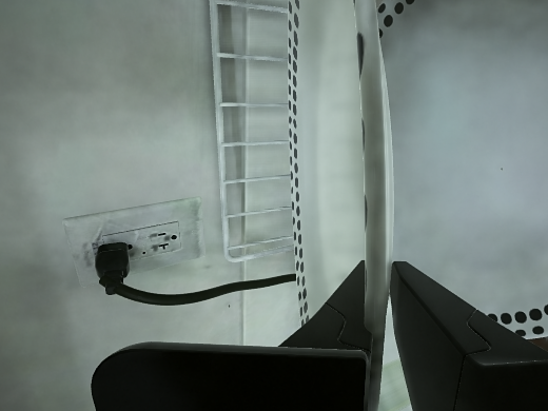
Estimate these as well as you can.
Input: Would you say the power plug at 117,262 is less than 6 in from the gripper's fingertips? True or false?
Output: false
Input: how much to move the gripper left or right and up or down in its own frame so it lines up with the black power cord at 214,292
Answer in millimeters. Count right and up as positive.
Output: (-130, -133)
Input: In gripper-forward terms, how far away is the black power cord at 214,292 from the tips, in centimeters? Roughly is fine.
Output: 19
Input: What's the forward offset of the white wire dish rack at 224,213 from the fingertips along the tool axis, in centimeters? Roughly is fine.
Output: 23
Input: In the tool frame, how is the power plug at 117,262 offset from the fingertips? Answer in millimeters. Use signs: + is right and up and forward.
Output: (-204, -93, 175)
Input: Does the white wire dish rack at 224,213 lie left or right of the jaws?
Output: left
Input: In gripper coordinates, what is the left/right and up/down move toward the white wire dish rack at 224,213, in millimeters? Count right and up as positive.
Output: (-125, -67)
